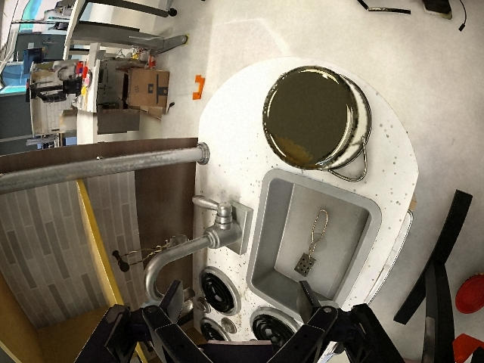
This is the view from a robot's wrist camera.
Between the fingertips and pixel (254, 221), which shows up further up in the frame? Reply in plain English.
In the frame, pixel (254, 221) appears further up.
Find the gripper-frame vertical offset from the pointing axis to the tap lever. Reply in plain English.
A correction of 0.034 meters up.
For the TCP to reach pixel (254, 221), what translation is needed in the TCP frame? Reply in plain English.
0.023 meters to the right, 0.001 meters up and 0.209 meters forward to get there.
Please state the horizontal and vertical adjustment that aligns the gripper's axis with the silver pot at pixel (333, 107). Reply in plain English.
Roughly 0.091 meters to the right and 0.153 meters up.
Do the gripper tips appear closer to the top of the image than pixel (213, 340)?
Yes.
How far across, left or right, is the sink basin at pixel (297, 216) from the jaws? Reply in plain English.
My estimate is 0.103 meters to the right.
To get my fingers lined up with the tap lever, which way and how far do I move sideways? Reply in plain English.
Close to 0.055 meters to the left.
